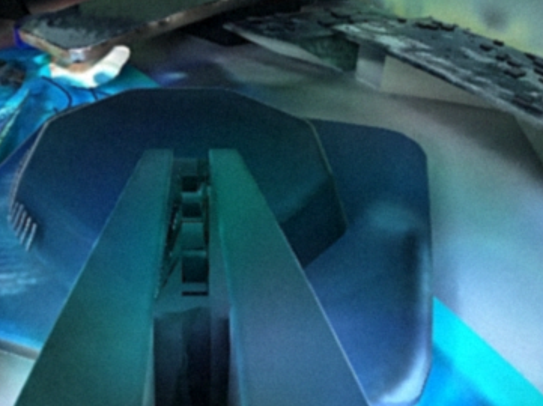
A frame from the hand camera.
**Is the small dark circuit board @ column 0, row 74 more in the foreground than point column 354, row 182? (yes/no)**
No.

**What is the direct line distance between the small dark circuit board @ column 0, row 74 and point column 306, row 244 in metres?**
0.191

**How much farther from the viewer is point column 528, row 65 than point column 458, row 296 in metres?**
0.119

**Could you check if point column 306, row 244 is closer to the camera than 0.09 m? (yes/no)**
No.

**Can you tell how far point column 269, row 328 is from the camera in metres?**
0.034

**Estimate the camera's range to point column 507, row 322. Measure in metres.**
0.138

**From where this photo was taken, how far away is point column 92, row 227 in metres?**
0.117

